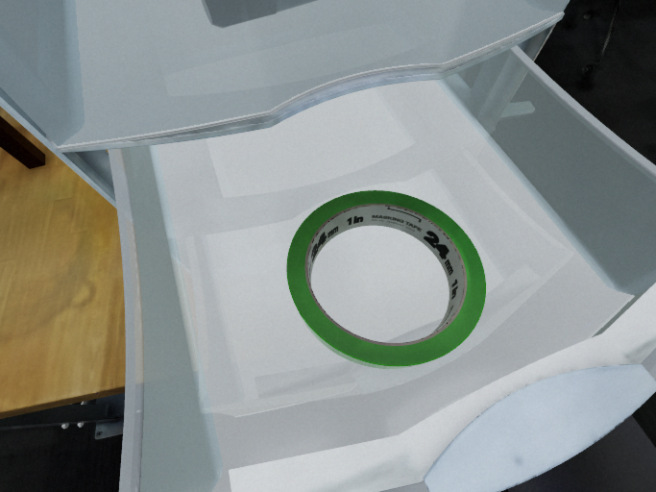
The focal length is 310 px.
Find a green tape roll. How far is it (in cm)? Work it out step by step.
Pixel: (383, 202)
Endpoints: (296, 308), (475, 248)
Size in the image = sqrt((475 - 296)**2 + (308 - 248)**2) = 189 px
Real size ~ 9.8 cm
Depth = focal length * real size / size in the image = 310 * 9.8 / 189 = 16.1 cm
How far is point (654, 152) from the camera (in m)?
1.362
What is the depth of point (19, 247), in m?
0.358
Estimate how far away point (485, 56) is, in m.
0.157
